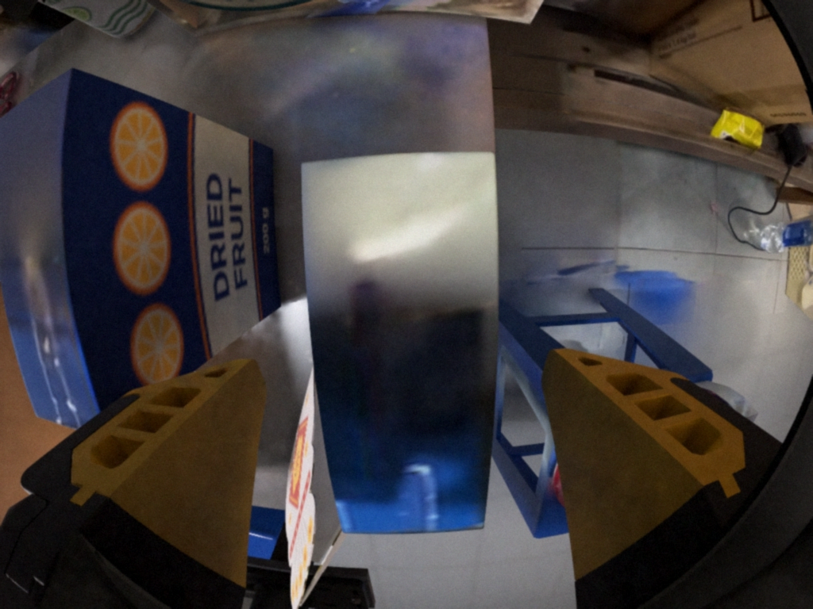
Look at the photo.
[INFO] end effector to the spot at column 209, row 253 axial: 6.4 cm
[INFO] left/right shift for the spot at column 209, row 253: 8.6 cm to the left
[INFO] gripper advance to level with the spot at column 380, row 227: 0.9 cm
[INFO] distance from fingertips to the spot at column 342, row 193: 4.9 cm
